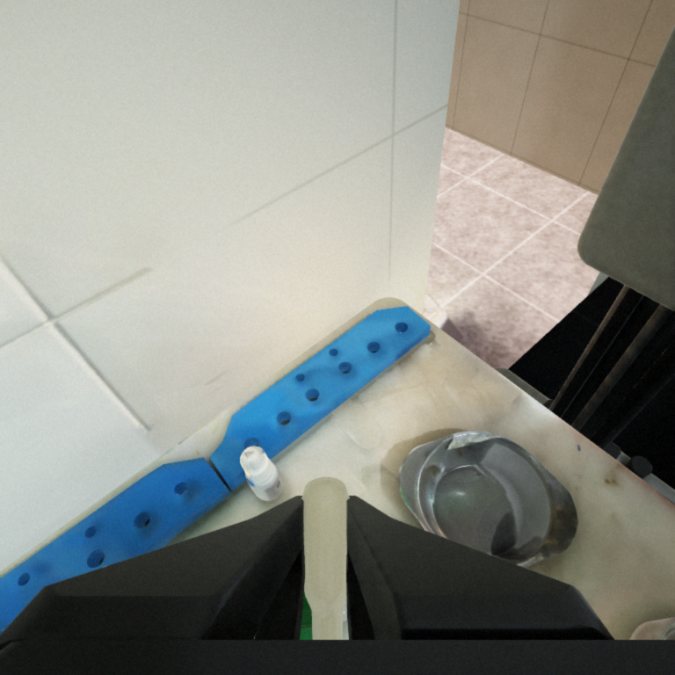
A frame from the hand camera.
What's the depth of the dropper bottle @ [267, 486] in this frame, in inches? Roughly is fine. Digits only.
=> 12
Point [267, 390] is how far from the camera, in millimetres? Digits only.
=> 375
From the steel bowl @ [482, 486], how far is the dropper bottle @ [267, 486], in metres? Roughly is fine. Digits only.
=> 0.15
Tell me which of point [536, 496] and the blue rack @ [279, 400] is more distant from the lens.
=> blue rack @ [279, 400]
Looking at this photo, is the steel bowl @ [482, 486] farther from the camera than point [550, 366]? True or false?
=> False
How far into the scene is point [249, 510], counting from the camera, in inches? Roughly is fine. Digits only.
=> 13
